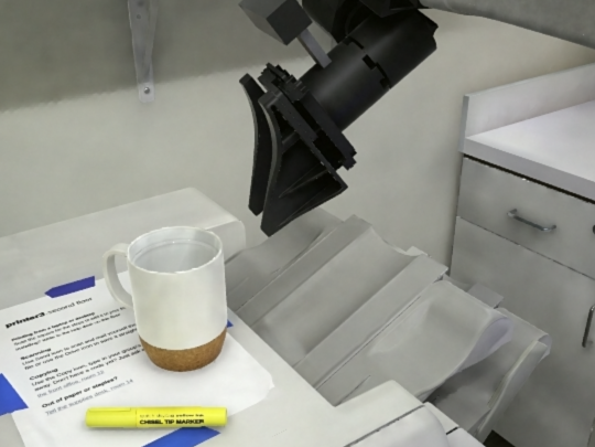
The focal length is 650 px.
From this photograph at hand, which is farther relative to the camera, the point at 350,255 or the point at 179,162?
the point at 179,162

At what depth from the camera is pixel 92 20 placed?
1001mm

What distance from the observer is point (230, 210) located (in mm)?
1296

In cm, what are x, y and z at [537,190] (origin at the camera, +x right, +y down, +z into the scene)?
(52.5, -7.3, 147.5)

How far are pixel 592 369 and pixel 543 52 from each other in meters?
0.779

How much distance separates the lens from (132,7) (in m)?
1.027

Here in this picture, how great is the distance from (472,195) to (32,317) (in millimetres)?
1197

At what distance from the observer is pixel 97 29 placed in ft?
3.316

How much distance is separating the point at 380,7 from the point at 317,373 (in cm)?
40.1

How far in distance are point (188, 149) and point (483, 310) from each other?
0.661 metres

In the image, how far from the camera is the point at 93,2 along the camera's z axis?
99.2cm

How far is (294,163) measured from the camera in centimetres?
52.8

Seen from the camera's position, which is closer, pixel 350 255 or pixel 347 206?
pixel 350 255

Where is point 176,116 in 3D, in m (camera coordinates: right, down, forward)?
(-0.215, -0.191, 1.149)

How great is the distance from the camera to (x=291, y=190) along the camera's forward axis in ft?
1.748

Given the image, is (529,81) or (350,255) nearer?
(350,255)

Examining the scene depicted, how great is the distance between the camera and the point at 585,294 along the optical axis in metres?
1.447
